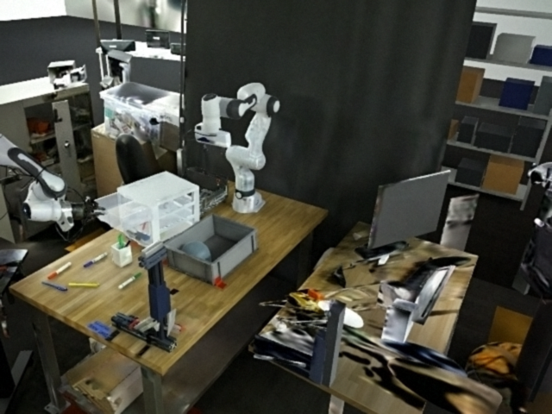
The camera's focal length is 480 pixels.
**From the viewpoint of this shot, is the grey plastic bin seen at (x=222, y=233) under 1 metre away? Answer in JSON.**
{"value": false}

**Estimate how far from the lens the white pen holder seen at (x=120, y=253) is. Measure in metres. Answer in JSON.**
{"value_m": 2.30}

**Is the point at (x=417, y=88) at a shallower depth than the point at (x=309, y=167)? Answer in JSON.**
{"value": true}

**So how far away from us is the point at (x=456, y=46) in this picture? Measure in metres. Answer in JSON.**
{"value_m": 2.37}

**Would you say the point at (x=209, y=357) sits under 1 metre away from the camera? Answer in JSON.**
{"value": false}

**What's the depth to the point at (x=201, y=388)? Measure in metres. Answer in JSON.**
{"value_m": 2.46}

